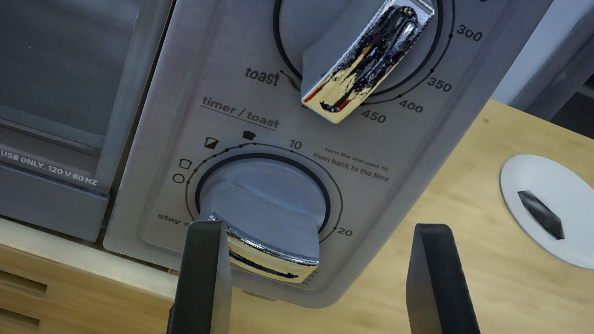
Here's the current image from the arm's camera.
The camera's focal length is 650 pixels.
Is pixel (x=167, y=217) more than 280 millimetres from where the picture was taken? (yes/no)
No

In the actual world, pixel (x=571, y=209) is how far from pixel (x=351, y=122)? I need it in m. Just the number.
0.321

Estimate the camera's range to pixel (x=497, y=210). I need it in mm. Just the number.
405

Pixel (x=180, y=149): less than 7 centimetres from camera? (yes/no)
No

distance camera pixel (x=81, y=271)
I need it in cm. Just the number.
20.1

